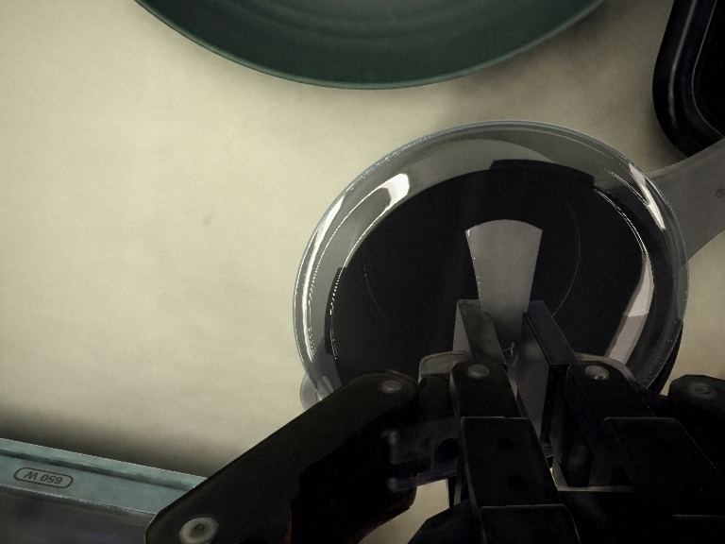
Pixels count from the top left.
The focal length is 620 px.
Prompt: Could you work out the distance between the spot at 712,307 and the spot at 585,416 in m?
Response: 0.209 m

Prompt: How far from the camera would you say the spot at 211,117 is in m?
Response: 0.263 m

Prompt: Estimate the distance from the camera to the spot at 712,307. Use m.
Response: 0.286 m

Prompt: Kindly provide the distance between the spot at 211,117 and the spot at 170,137. Use m.
Response: 0.021 m

Prompt: Which of the spot at 585,416 and the spot at 202,190 is the camera farther from?
Response: the spot at 202,190

Prompt: I want the depth gap: how far behind the spot at 523,322 is the spot at 170,137 in m?
Response: 0.108 m

Prompt: Find the depth of the spot at 92,81. Use m.
Response: 0.259 m

Prompt: distance the spot at 523,322 and the spot at 92,81
Use m.
Response: 0.206 m

